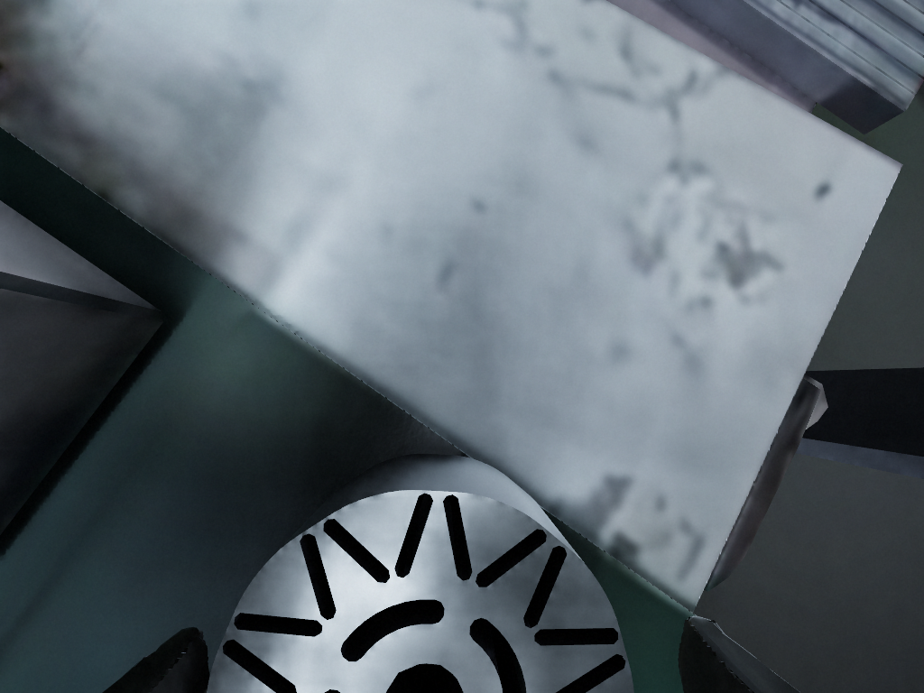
Q: how much do we translate the arm in the plane normal to the approach direction to target point x=106, y=401
1. 3.6 inches right, then 1.3 inches up
2. 3.6 inches left, then 1.3 inches down
3. 3.6 inches right, then 1.3 inches down
4. 3.6 inches left, then 1.3 inches up
A: 4
Q: Give the lateral move that would center the gripper on point x=695, y=161.
1. 3.0 inches right
2. 3.0 inches left
A: 1
Q: How far do I shift left or right to line up with point x=143, y=154?
1. 3.3 inches left
2. 3.3 inches right
A: 1
Q: Please tell me the depth of point x=106, y=401 as seen from the camera.
1. 4.7 inches
2. 8.3 inches
A: 1
Q: How much should the hand move up or down, in its own frame, to line up with point x=143, y=154?
1. 3.7 inches up
2. 3.7 inches down
A: 1
Q: Along the gripper's forward direction, how far do the fingertips have left to point x=143, y=154?
1. 13.1 inches
2. 6.3 inches
3. 3.0 inches
A: 3
Q: Would you say the end effector should go up or down, in its camera view, to point directly at point x=695, y=161?
1. up
2. down
A: 1
Q: Advance the TCP 2 inches along its approach direction: would it remain short of point x=695, y=161?
1. No
2. Yes
A: 2
